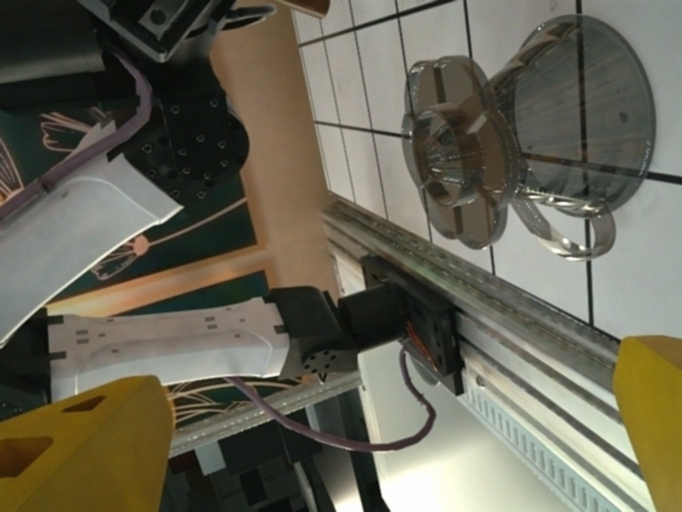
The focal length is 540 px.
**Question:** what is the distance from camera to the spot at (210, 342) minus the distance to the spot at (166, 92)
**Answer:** about 169 millimeters

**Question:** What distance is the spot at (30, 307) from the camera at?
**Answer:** about 362 millimeters

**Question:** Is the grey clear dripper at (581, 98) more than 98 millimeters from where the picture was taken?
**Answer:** yes

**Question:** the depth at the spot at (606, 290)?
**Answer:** about 305 millimeters

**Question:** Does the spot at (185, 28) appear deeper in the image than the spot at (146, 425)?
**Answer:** yes

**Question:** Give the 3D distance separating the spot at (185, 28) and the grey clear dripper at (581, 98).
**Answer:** about 174 millimeters

